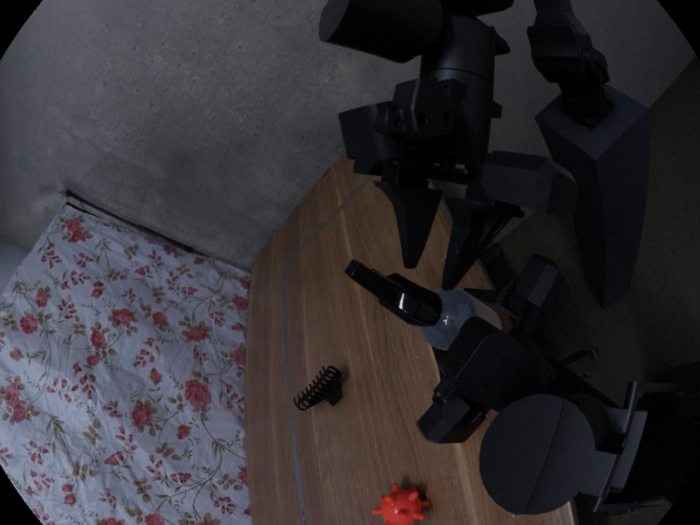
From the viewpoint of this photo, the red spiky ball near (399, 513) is 0.222 m away.
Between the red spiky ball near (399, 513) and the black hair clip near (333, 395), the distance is 0.247 m.
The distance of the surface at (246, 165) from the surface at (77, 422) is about 0.891 m.
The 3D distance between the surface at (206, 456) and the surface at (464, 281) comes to 0.756 m.
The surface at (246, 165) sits 0.797 m from the camera.
